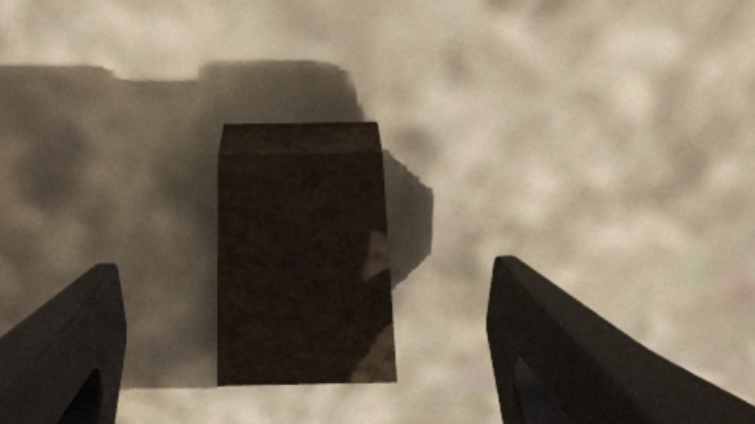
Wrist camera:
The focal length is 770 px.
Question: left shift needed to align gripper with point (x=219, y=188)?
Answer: Yes.

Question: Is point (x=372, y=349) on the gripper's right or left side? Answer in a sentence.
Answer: Point (x=372, y=349) is positioned to the gripper's right.

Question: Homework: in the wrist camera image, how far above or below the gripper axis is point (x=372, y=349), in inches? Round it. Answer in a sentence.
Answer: For the arm to point straight at point (x=372, y=349), its up/down shift in the gripper's own frame is 1 in down.

